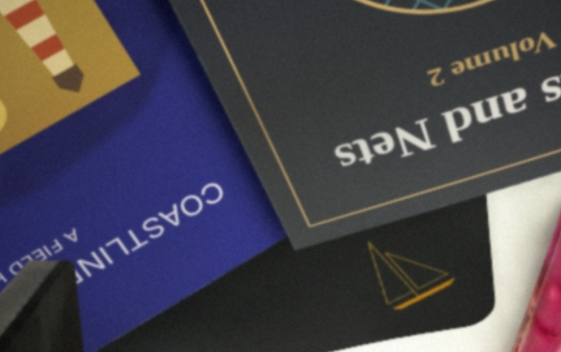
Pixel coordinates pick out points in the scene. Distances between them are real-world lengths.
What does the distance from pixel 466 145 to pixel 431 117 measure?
21mm

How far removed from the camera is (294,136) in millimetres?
322

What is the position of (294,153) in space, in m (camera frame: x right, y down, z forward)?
(0.006, -0.009, 0.326)

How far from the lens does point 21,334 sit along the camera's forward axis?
102 millimetres

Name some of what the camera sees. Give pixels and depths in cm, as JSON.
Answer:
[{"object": "pink tube", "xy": [551, 323], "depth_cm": 42.3}]

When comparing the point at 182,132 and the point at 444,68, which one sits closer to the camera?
the point at 444,68

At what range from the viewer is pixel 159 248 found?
1.142ft

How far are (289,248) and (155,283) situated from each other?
0.09 meters

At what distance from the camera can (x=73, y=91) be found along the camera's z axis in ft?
1.00

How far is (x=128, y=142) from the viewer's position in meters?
0.32

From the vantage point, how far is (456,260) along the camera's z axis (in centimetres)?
42.8

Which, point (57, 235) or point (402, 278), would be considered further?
point (402, 278)

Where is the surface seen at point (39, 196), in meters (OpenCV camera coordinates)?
(-0.096, 0.008, 0.319)

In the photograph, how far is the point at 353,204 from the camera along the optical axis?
1.123 feet

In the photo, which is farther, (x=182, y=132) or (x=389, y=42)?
(x=182, y=132)

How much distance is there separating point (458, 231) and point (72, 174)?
20.4cm

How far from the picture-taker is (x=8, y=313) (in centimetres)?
10.5

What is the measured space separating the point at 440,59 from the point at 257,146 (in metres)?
0.08
